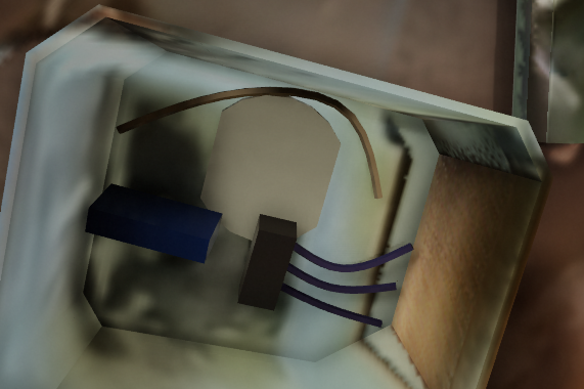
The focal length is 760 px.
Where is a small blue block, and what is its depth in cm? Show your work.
Location: (156, 219)
Edges: (91, 205), (215, 239)
Size in the image = sqrt((215 - 91)^2 + (239 - 205)^2) = 129 px
Real size: about 1.9 cm
Distance = focal length * real size / size in the image = 760 * 1.9 / 129 = 11.2 cm
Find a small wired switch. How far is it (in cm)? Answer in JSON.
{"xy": [254, 286], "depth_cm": 12.0}
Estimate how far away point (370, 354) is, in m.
0.126
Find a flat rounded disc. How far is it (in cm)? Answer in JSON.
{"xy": [285, 162], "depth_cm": 11.8}
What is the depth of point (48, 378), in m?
0.110
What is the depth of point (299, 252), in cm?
12.0
